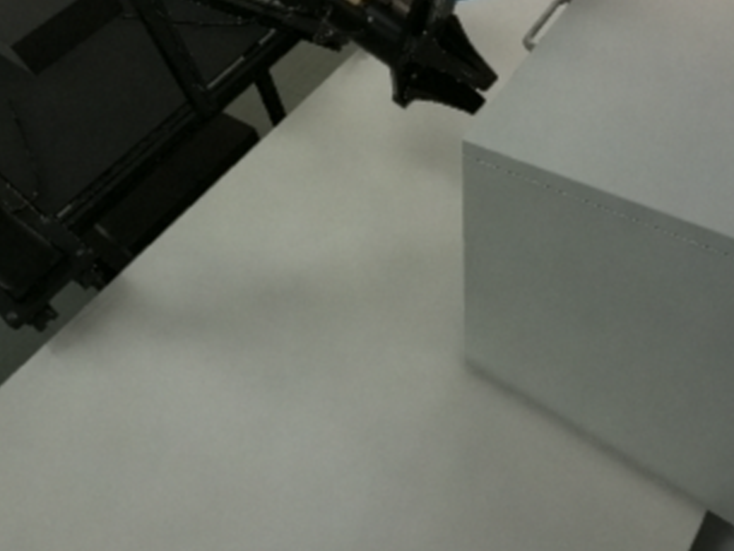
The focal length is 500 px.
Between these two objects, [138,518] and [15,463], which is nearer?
[138,518]

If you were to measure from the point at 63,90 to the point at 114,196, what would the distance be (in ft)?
1.00

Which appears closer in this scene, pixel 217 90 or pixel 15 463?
pixel 15 463

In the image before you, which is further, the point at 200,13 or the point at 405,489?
the point at 200,13

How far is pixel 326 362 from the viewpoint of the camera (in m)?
0.56

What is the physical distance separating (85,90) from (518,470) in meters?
0.91

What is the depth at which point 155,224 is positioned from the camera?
1.01 metres

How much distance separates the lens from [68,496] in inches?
21.16

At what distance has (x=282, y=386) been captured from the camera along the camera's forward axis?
0.56 meters

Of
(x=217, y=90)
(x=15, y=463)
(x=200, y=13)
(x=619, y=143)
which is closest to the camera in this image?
(x=619, y=143)

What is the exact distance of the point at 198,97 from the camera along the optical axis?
729mm

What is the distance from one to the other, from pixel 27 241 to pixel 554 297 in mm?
568

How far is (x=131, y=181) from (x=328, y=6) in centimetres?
45.2

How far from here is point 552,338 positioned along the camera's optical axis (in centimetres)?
37.1

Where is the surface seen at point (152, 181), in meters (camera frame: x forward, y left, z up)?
(1.067, 0.482, 0.220)

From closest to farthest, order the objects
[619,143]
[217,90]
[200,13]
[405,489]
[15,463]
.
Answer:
[619,143]
[405,489]
[15,463]
[217,90]
[200,13]

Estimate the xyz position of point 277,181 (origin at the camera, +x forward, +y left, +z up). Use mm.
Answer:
(709, 133, 144)

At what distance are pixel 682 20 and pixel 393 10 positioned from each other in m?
0.26

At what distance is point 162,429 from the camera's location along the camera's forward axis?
55.7 cm

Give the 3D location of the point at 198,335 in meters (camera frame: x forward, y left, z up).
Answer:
(0.607, 0.210, -0.068)

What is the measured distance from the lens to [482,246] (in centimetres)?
32.6

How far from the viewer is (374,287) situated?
1.972 ft

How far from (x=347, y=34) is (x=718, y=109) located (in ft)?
1.03
